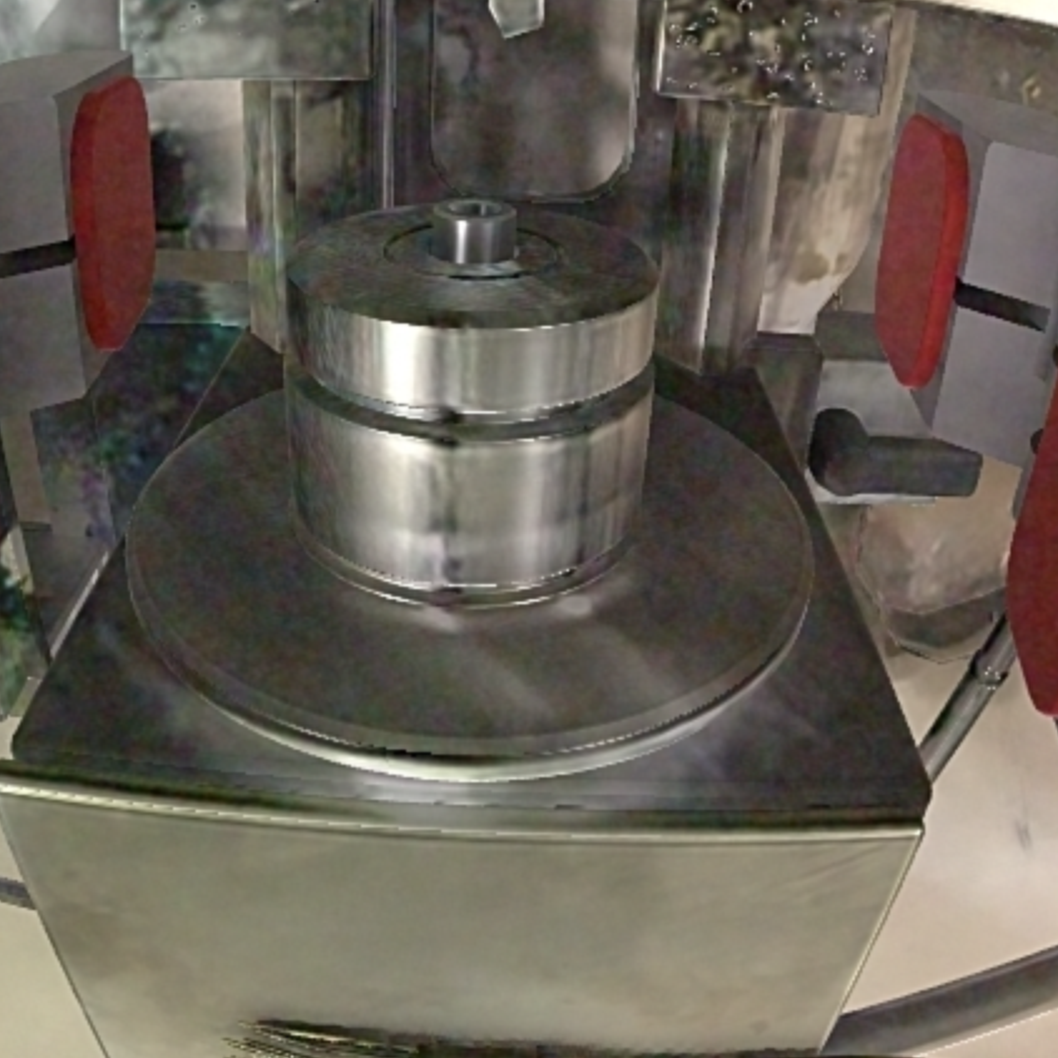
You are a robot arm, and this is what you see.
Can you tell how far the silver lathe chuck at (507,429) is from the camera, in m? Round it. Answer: That's 0.18 m.
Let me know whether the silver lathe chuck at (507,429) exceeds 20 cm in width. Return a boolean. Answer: False
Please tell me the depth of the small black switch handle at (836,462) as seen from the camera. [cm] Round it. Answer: The depth is 49 cm.
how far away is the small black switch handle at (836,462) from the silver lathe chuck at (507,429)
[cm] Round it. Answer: It's about 34 cm.
